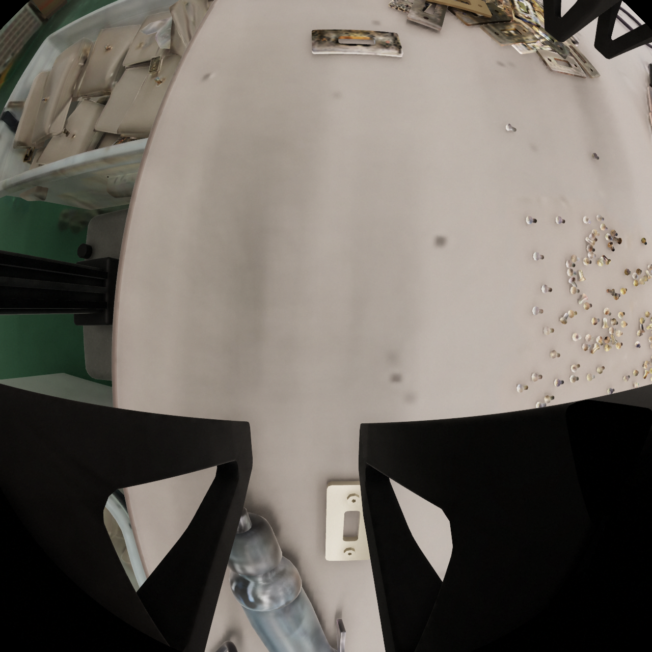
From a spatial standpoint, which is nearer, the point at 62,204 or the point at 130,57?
the point at 130,57

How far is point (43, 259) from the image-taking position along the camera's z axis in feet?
1.206

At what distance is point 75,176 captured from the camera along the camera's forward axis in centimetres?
45.7

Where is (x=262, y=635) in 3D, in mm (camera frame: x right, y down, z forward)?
(-31, 152, 91)

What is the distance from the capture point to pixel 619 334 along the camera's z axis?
11.2 centimetres

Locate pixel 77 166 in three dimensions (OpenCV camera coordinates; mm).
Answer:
(-435, -280, 352)

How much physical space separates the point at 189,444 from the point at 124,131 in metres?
0.728

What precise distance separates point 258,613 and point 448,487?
0.134m

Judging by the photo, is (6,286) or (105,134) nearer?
(6,286)

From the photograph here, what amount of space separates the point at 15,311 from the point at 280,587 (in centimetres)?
55.1

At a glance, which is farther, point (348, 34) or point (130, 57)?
point (130, 57)

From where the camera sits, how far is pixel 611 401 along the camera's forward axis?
10 mm

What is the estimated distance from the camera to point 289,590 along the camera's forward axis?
9.4 cm

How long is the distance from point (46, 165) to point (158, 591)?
0.693 meters

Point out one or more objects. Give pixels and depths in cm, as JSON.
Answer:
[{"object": "slotted metal plate", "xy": [546, 61], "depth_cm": 10.5}]

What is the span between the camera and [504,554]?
0.014 metres

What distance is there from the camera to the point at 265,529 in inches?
3.99

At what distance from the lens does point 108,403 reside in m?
0.673
